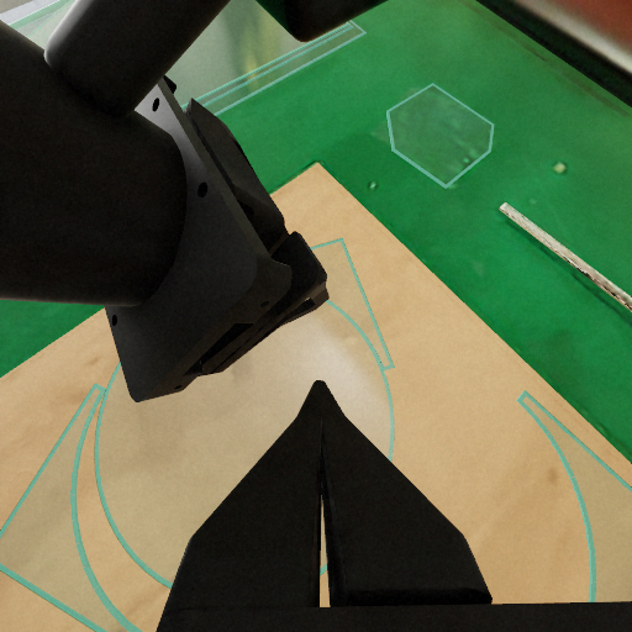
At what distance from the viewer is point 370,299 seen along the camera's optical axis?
170 mm

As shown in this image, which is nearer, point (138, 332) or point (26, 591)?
point (138, 332)

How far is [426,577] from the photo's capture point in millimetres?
32

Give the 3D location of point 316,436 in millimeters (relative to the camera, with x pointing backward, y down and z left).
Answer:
(-64, 32, 0)

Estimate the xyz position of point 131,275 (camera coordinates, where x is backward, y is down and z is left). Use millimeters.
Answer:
(-62, -10, 47)

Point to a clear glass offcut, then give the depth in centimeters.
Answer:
(75, 590), 12.7 centimeters

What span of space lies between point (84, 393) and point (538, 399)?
287 millimetres

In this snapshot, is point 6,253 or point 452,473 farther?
point 452,473

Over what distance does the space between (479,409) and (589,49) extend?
32.6cm

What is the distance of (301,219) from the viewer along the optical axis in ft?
0.617

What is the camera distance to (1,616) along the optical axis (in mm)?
126

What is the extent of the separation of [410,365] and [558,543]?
11.9 centimetres

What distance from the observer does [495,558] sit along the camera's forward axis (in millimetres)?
131

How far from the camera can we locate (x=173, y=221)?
0.205 feet

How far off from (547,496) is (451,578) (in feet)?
0.557

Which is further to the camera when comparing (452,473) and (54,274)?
(452,473)

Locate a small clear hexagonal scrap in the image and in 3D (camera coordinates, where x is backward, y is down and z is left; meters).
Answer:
(426,135), at (-0.213, -0.158, -0.097)

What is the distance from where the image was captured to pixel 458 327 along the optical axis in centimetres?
16.4

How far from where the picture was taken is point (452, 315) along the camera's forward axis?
0.547 ft
